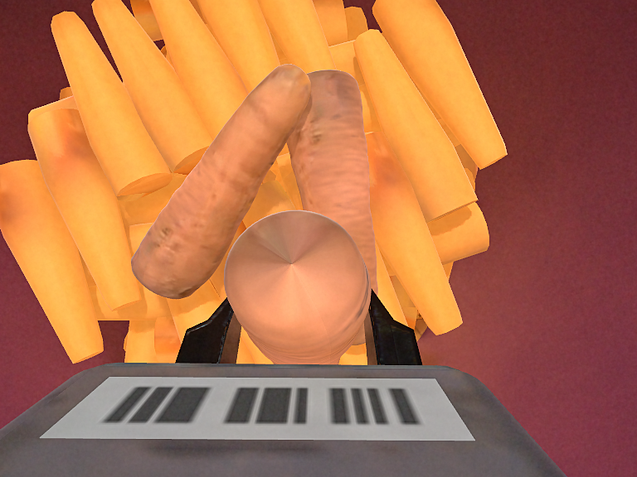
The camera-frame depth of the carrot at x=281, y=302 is 132 millimeters.
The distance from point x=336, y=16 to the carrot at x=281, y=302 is 298 millimeters.
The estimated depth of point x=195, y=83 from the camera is 332 millimeters.
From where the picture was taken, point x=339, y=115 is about 285 millimeters away.
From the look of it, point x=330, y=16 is 369 millimeters from the camera.
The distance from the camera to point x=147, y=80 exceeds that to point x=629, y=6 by 92 millimeters.
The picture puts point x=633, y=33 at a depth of 243 millimeters.
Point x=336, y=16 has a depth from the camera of 369 millimeters.
